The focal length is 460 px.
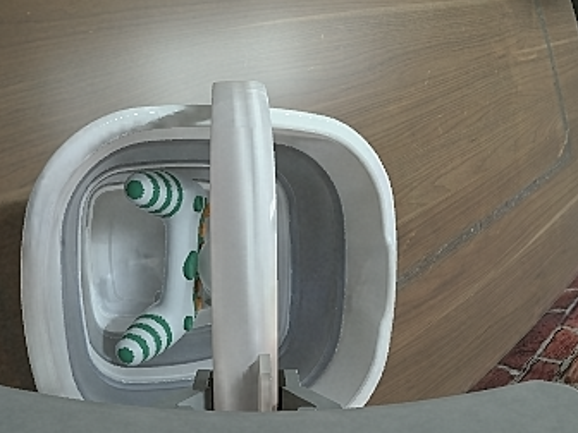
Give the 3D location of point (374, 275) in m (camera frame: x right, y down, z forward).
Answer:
(0.062, 0.044, 0.333)

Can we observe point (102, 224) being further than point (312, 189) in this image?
Yes

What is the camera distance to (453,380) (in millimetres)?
699

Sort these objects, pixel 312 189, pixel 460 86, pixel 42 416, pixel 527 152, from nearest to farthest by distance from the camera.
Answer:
1. pixel 42 416
2. pixel 312 189
3. pixel 460 86
4. pixel 527 152

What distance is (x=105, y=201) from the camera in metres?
0.41

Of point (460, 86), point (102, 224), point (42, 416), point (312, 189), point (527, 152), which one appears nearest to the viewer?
point (42, 416)

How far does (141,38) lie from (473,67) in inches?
20.68

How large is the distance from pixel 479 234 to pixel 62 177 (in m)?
0.65

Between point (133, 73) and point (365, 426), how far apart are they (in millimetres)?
395

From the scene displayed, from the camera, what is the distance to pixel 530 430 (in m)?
0.10

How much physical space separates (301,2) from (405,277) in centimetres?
38.3

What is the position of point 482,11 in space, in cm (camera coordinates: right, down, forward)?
(34.3, -34.2, 69.2)

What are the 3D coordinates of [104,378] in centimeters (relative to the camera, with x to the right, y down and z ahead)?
(-13.4, 12.6, 31.2)

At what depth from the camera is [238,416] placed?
116 millimetres

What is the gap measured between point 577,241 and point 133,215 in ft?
3.12

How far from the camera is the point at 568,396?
11.2cm

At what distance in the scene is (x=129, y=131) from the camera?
222 millimetres

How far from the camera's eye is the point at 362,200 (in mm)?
326

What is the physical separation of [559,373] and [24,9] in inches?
35.61

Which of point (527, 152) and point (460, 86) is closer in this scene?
point (460, 86)

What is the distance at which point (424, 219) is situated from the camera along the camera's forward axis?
0.63m

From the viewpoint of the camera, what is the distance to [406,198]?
60.7cm

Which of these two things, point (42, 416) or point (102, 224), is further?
point (102, 224)
